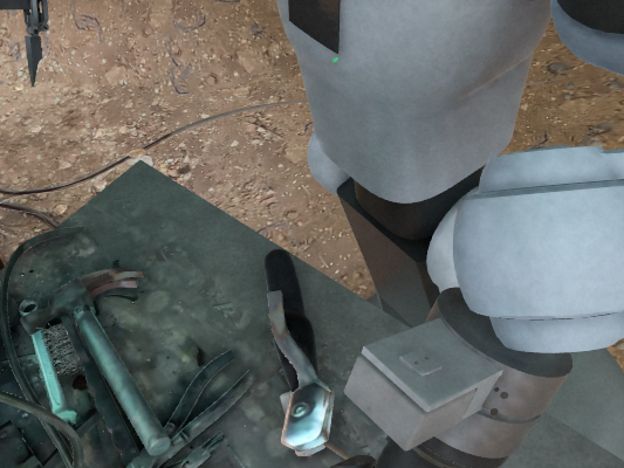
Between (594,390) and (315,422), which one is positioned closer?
(315,422)

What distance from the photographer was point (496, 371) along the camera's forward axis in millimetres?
360

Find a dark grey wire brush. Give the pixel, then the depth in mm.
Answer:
[116, 431], 752 mm

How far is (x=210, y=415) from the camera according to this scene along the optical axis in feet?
2.513

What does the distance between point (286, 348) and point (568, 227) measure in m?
0.457

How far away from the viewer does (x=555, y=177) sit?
0.346m

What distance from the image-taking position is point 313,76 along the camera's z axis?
0.735 m

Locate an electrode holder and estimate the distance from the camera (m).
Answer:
(312, 433), 0.720 m

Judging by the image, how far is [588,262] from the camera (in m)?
0.331

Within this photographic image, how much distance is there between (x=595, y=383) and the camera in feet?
4.443

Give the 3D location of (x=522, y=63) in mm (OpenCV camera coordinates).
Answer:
(195, -158, 715)

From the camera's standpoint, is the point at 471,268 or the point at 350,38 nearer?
the point at 471,268

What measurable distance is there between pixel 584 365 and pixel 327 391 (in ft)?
2.650

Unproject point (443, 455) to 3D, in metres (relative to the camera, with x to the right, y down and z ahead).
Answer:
(0.066, 0.112, 0.389)

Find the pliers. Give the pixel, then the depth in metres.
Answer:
(190, 434), 0.756 metres

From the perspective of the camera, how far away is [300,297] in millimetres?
829

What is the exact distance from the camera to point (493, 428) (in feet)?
1.239

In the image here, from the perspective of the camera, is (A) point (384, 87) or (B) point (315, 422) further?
(B) point (315, 422)

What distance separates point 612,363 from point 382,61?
98.6 centimetres

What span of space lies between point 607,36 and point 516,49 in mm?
147
